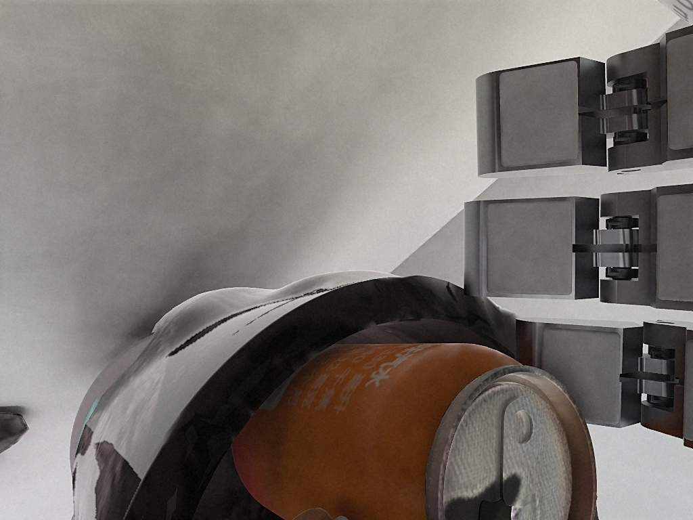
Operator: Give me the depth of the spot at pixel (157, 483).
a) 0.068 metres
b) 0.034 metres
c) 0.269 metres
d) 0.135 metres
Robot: d)
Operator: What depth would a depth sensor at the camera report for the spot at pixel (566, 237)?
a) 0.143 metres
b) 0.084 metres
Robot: a)
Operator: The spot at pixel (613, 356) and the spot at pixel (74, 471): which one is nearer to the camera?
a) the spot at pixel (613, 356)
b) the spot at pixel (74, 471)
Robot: a)
